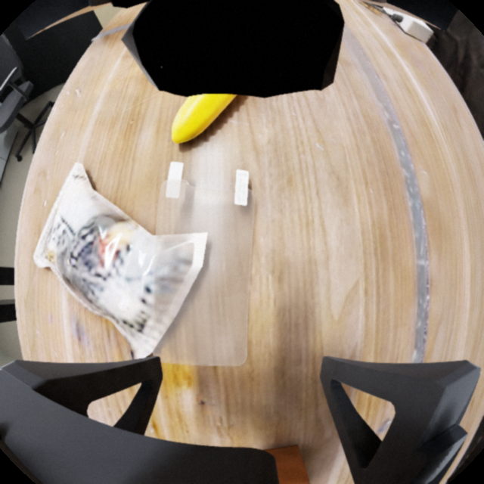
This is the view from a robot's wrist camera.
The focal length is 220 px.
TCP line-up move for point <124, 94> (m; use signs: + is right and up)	(-0.141, +0.243)
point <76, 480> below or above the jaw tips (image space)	below
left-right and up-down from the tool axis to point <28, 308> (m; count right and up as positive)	(-0.251, -0.012)
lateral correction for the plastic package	left
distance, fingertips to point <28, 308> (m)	0.259
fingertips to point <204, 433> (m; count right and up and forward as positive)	(-0.034, -0.110, +0.047)
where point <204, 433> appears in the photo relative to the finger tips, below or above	below
